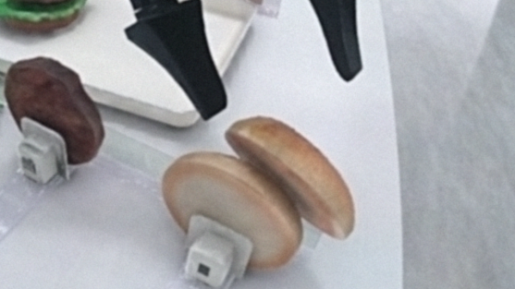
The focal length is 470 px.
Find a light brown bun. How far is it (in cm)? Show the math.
Pixel: (236, 196)
Opposite edges: (166, 169), (301, 244)
Size in pixels = √((301 - 166)² + (244 - 169)²) = 154 px
Real size ≈ 9.0 cm
Distance = focal length × real size / size in pixels = 470 × 9.0 / 154 = 27.5 cm
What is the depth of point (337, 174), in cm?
23.6
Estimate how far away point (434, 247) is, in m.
1.249
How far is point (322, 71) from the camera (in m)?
0.517
